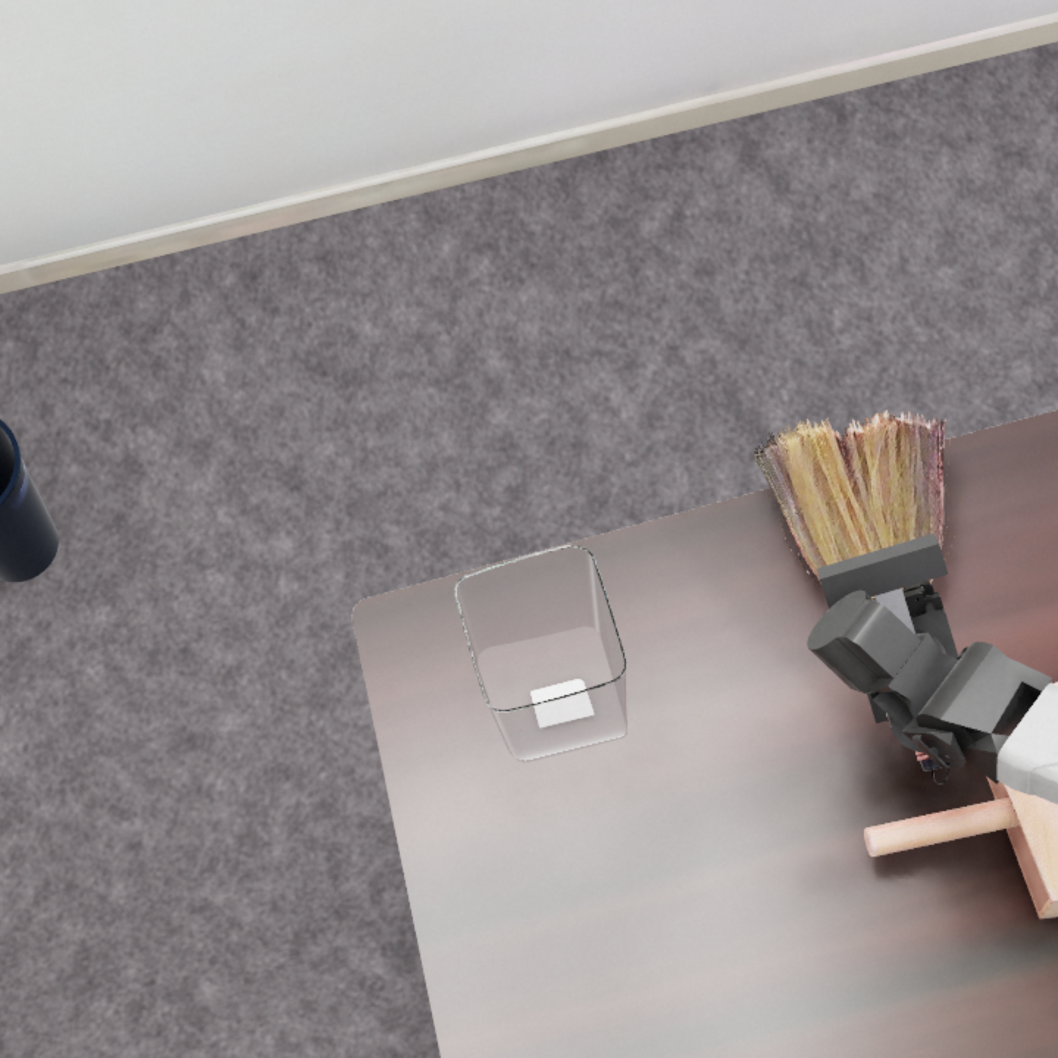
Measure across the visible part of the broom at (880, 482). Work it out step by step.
Real size ≈ 13.9 cm
Edge pixels: (780, 506), (943, 467)
Size in pixels = sqrt((943 - 780)^2 + (506 - 467)^2) = 168 px
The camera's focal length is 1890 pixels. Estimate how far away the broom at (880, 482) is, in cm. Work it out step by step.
Distance = focal length * real size / size in pixels = 1890 * 13.9 / 168 = 156.4 cm
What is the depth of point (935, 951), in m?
1.514
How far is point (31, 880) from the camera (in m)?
2.364
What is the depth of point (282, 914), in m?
2.314
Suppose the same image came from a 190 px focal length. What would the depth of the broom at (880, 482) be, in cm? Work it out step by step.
Distance = focal length * real size / size in pixels = 190 * 13.9 / 168 = 15.7 cm
